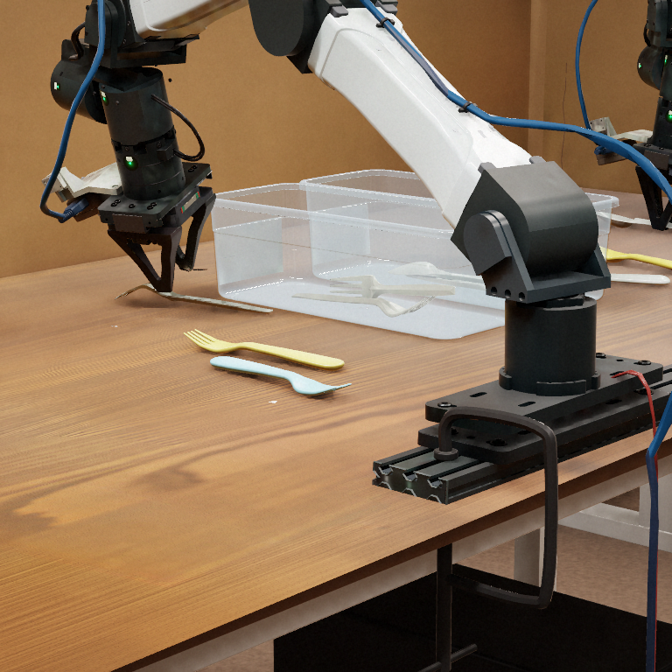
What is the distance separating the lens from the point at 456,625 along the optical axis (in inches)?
69.70

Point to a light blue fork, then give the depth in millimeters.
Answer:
(303,385), 1393 millimeters

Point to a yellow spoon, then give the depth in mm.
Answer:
(612, 255), 1929 mm

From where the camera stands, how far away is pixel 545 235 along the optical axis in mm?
1197

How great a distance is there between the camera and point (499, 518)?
1165 millimetres

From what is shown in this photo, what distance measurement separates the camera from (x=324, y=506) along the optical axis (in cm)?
112.1

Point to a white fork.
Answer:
[245,308]

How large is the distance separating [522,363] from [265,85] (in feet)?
3.101

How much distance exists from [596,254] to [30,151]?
31.34 inches

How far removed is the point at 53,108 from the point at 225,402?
610mm

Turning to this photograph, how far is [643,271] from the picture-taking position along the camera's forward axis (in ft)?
6.130

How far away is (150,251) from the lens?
1.988 m

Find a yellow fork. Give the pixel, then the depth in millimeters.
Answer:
[218,344], 1532 millimeters

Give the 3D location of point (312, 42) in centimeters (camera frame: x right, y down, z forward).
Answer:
(-1.7, -21.8, 133.3)

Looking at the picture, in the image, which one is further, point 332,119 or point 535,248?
point 332,119

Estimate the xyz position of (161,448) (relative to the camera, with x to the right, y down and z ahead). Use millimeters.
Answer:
(-121, 78, 1245)

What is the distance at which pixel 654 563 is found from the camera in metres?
1.218

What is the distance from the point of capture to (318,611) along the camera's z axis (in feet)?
3.671

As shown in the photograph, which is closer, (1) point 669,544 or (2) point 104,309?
(2) point 104,309

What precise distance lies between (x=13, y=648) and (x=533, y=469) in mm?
414

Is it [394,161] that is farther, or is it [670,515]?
[670,515]
